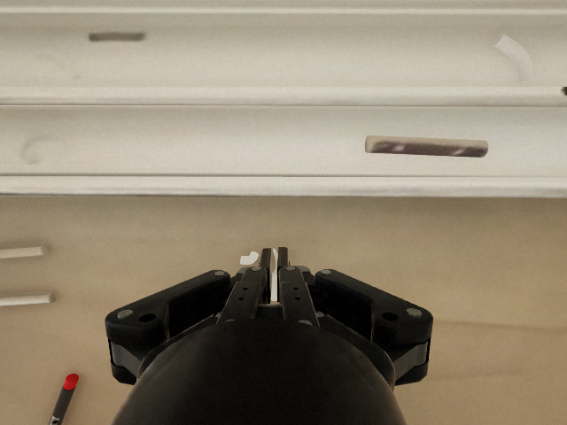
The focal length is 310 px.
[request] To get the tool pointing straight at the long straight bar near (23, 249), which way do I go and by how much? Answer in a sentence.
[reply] Relative to where the gripper currently aims, the long straight bar near (23, 249) lies 174 millimeters to the left and 6 millimeters up.
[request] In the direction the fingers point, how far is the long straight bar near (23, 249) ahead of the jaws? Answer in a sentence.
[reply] In the gripper's forward direction, the gap from the tips to the long straight bar near (23, 249) measures 7 millimeters.
